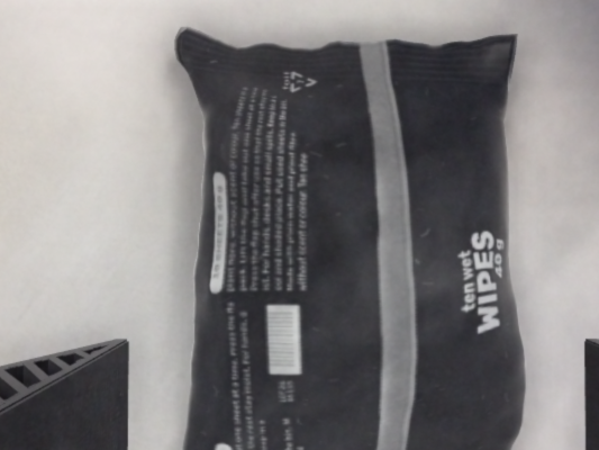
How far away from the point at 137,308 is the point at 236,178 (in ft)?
0.192

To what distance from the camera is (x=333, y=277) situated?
79mm

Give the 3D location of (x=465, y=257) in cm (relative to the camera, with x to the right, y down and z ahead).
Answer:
(3.6, 0.7, 8.0)

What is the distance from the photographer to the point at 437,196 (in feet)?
0.270

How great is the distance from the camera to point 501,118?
0.317 feet

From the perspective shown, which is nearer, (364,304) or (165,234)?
(364,304)

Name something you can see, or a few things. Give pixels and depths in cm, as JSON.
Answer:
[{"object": "black packet", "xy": [405, 236], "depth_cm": 7.9}]

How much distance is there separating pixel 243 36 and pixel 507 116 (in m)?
0.081

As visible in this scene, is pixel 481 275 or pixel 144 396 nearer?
pixel 481 275

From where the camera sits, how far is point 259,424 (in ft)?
0.263

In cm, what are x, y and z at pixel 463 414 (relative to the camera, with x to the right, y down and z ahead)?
(3.8, 4.3, 8.5)

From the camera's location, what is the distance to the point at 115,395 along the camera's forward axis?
7.4 centimetres

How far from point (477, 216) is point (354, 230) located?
0.094ft

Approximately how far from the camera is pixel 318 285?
0.078 meters

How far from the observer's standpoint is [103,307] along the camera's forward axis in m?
0.114

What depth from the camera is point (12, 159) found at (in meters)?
0.116

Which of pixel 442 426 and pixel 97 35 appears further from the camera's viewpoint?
pixel 97 35

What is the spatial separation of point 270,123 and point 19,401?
63 millimetres
